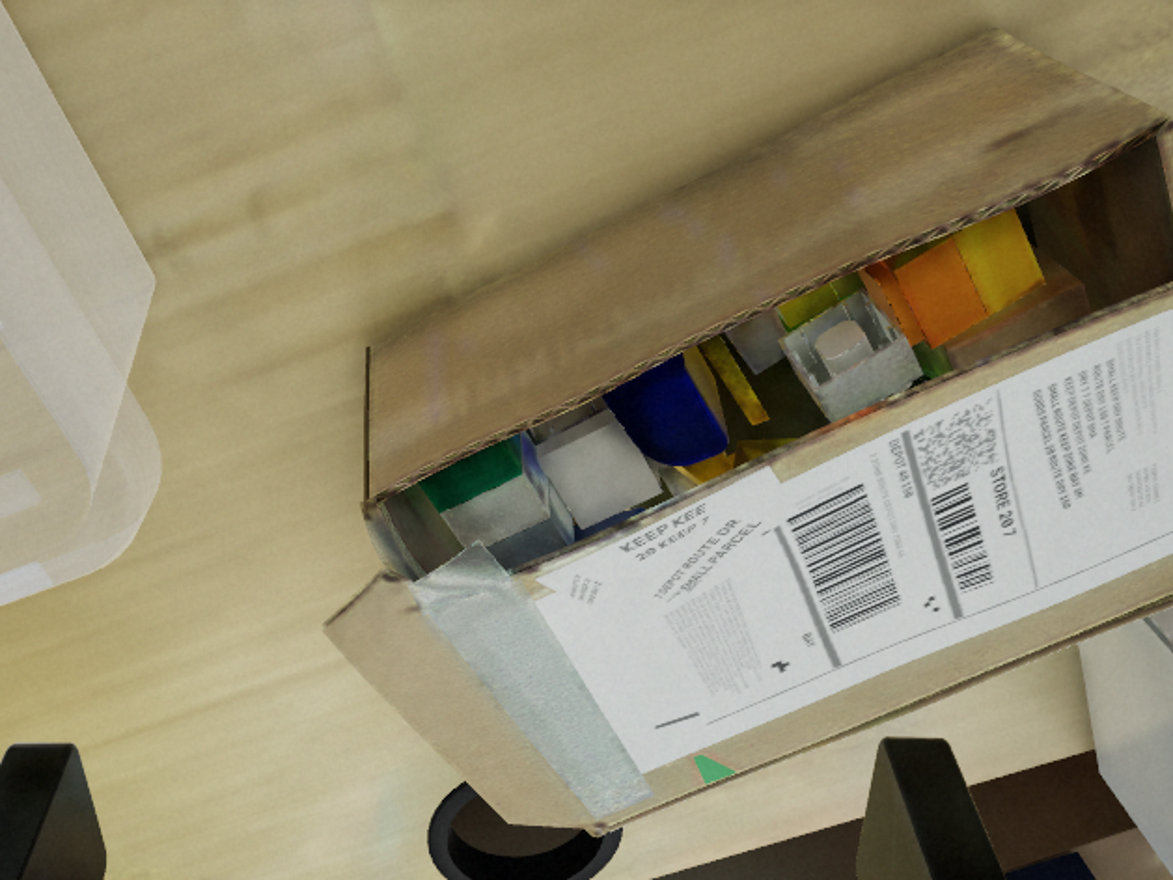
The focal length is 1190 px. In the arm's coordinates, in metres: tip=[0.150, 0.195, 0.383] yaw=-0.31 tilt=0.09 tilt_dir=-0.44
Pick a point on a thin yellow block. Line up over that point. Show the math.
Thin yellow block: at (746, 403)
Going straight down, the gripper lands at: (418, 120)
Offset right in the picture ≈ 0.105 m
Offset up in the picture ≈ -0.081 m
Picture right, in the arm's axes = (cos(yaw), sin(yaw)) = (cos(-0.31), sin(-0.31)) = (0.952, -0.305)
Picture up, in the arm's axes = (-sin(yaw), cos(yaw)) = (0.305, 0.952)
Move = offset right × picture right + offset up × picture up = 0.105 × (0.952, -0.305) + (-0.081) × (0.305, 0.952) = (0.075, -0.109) m
Goal = tip + move = (0.150, 0.195) + (0.075, -0.109) = (0.225, 0.086) m
Length of the move = √(0.075² + (-0.109)²) = 0.132 m
Already lined up (within 0.02 m)? 0.132 ≥ 0.02, so no
